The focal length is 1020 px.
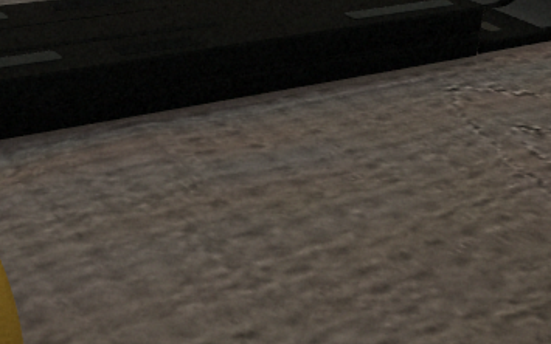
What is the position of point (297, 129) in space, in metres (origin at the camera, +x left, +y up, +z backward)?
(-0.006, 0.012, -0.291)

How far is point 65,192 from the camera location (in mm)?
245

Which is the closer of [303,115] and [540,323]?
[540,323]

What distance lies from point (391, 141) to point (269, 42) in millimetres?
50

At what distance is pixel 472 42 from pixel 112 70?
0.451 ft

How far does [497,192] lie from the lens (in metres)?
0.26

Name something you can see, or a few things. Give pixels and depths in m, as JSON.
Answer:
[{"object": "long black slab", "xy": [303, 20], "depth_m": 0.326}]

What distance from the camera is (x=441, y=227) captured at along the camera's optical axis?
24.5cm

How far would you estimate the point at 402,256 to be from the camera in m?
0.23

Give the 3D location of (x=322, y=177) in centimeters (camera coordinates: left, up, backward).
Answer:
(-1.2, -0.1, -26.4)

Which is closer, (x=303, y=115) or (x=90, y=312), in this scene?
(x=90, y=312)

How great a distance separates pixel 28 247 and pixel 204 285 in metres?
0.04

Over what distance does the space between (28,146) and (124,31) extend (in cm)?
5.4

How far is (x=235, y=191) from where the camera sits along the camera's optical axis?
0.830ft

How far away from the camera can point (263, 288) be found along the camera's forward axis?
0.703ft

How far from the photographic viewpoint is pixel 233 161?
268mm

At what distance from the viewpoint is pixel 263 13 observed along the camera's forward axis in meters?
0.33
